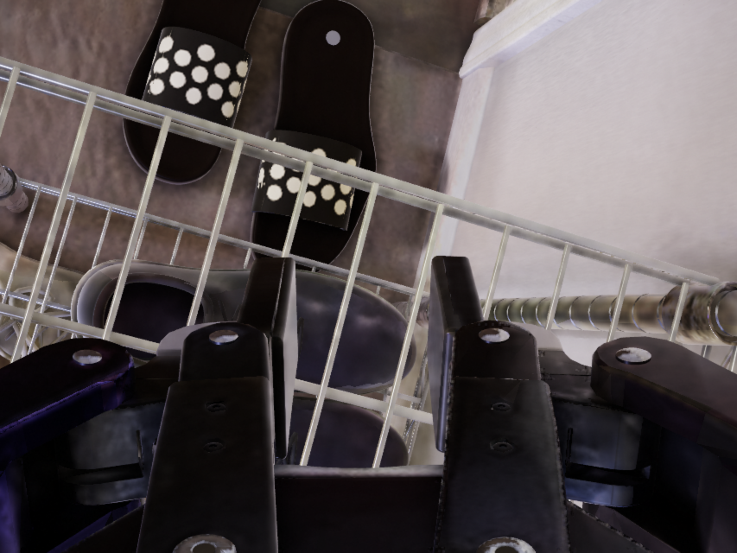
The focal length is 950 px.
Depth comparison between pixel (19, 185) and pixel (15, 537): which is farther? Pixel (19, 185)
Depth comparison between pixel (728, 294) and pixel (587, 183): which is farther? Pixel (587, 183)
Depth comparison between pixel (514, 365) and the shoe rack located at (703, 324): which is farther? The shoe rack located at (703, 324)
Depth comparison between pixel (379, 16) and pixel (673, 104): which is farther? Pixel (379, 16)
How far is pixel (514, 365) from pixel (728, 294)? Roughly 34.1 cm
